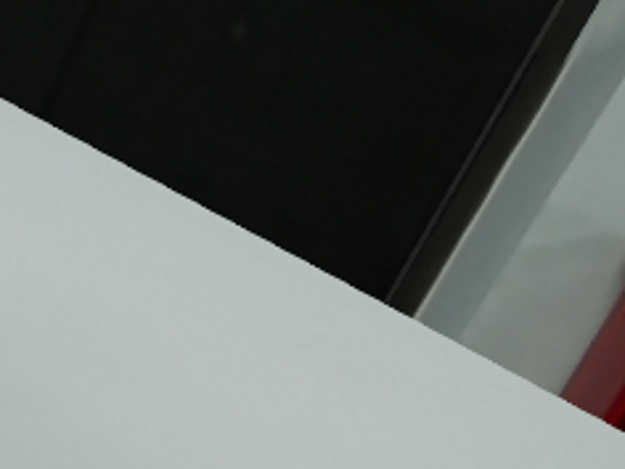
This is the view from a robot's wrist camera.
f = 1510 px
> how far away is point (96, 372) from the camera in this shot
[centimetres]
approximately 52.8cm
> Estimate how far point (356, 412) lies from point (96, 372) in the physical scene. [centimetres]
approximately 12.7cm
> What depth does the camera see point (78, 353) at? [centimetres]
approximately 53.3cm
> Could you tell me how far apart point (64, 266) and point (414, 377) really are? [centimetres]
approximately 17.3cm
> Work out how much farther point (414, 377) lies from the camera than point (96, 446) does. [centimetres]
approximately 19.3cm
